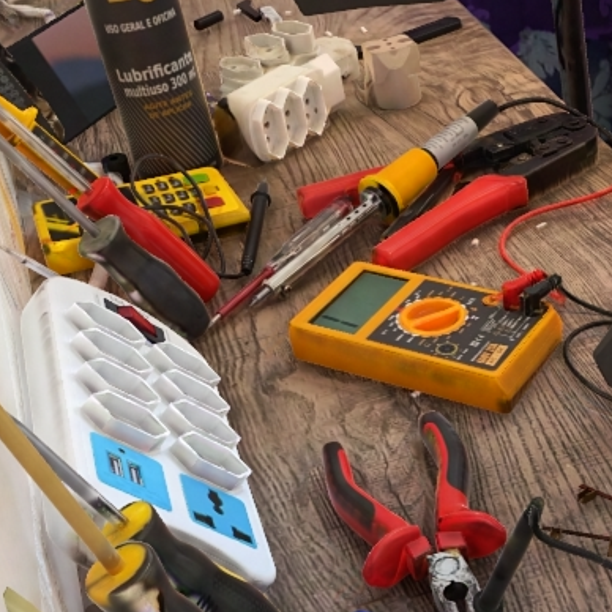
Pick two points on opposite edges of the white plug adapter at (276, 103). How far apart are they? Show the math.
Actual size ~ 5.3 cm
Edges: (263, 76), (298, 147)
Size in pixels = sqrt((298 - 263)**2 + (147 - 76)**2) = 79 px
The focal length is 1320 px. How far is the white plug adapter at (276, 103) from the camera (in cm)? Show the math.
Distance = focal length * actual size / size in pixels = 1320 * 5.3 / 79 = 88.6 cm
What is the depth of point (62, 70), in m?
0.956
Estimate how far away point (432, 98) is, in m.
0.941
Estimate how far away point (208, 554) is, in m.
0.514
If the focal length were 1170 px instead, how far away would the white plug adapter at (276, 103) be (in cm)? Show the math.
Distance = focal length * actual size / size in pixels = 1170 * 5.3 / 79 = 78.5 cm
